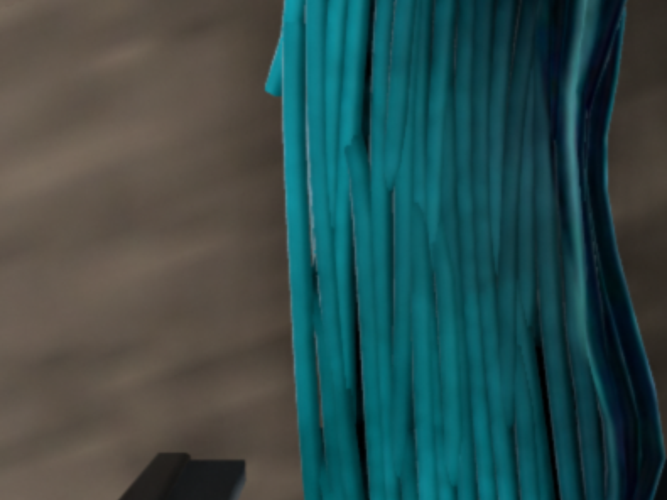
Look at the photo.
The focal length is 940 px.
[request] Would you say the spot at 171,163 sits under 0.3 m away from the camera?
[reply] Yes.
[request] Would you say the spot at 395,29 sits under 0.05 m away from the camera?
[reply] No.
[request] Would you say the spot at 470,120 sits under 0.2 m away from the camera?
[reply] Yes.
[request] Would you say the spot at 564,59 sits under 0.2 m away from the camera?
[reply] Yes.
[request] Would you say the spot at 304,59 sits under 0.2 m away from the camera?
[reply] Yes.
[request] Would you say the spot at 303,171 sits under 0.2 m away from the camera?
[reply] Yes.
